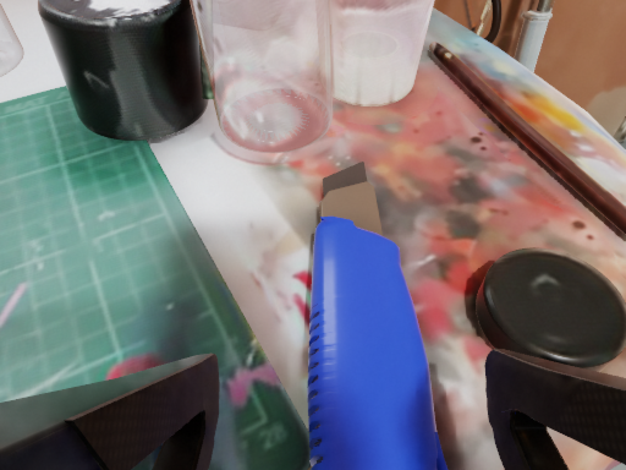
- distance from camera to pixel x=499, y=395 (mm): 98
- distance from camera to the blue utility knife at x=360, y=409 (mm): 115
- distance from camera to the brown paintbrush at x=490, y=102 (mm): 217
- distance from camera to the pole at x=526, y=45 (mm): 601
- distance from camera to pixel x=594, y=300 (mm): 138
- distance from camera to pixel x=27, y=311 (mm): 149
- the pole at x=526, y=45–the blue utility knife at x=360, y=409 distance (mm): 625
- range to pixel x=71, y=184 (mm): 189
